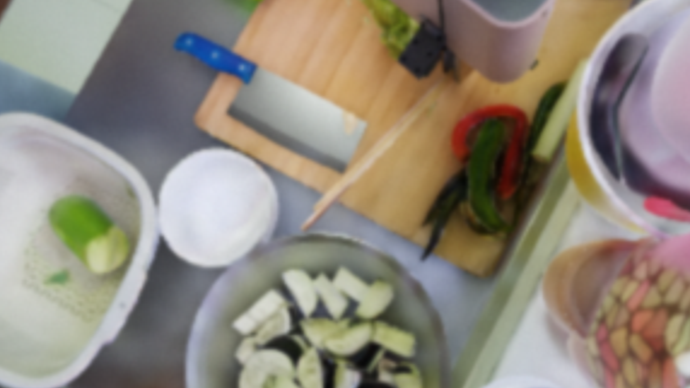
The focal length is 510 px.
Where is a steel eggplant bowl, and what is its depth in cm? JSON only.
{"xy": [215, 331], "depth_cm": 54.0}
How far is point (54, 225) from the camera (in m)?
0.583
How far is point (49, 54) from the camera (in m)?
1.516
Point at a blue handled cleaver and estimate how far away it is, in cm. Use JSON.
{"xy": [271, 114], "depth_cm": 58.9}
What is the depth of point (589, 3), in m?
0.565
